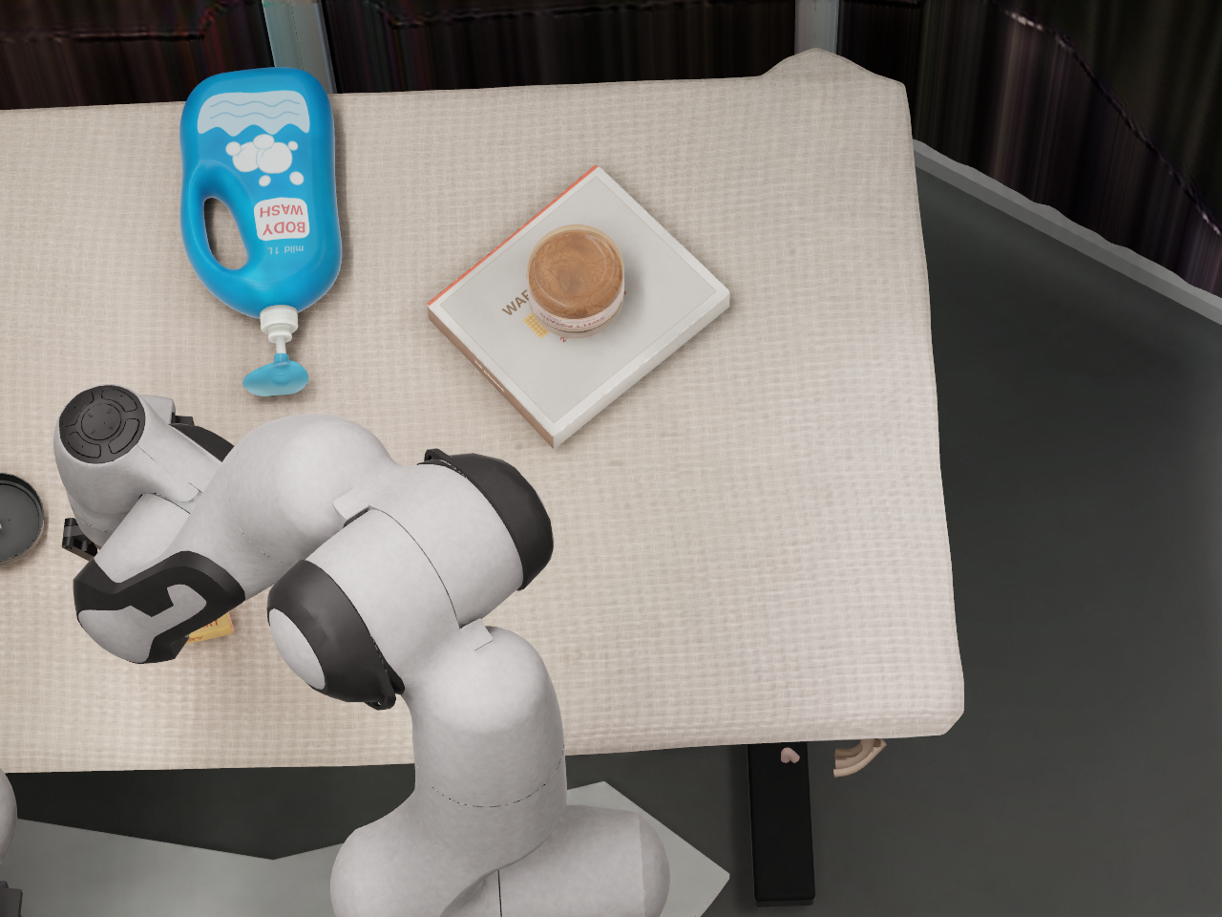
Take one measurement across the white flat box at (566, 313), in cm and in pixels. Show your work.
True size ≈ 20.7 cm
Endpoints: (487, 379), (667, 231)
Apparent size = √((667 - 487)² + (379 - 231)²) = 233 px
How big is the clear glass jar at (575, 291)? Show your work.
True size ≈ 9.1 cm
Endpoints: (575, 224), (575, 331)
Apparent size = 331 - 224 = 107 px
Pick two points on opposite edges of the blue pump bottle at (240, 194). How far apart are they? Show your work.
True size ≈ 13.5 cm
Endpoints: (180, 198), (335, 188)
Apparent size = √((335 - 180)² + (198 - 188)²) = 155 px
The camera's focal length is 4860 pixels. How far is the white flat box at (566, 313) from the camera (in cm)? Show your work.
Distance from the camera = focal length × true size / apparent size = 4860 × 20.7 / 233 = 431.8 cm
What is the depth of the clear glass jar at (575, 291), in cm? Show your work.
Distance from the camera = focal length × true size / apparent size = 4860 × 9.1 / 107 = 413.3 cm
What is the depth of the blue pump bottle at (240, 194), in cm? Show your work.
Distance from the camera = focal length × true size / apparent size = 4860 × 13.5 / 155 = 423.3 cm
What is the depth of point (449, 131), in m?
4.30
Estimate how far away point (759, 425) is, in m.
4.20
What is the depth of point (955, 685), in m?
4.11
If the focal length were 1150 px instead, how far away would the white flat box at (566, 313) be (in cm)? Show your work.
Distance from the camera = focal length × true size / apparent size = 1150 × 20.7 / 233 = 102.2 cm
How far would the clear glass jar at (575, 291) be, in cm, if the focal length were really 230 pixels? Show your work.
Distance from the camera = focal length × true size / apparent size = 230 × 9.1 / 107 = 19.6 cm
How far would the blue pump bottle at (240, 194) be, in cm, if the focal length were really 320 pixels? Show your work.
Distance from the camera = focal length × true size / apparent size = 320 × 13.5 / 155 = 27.9 cm
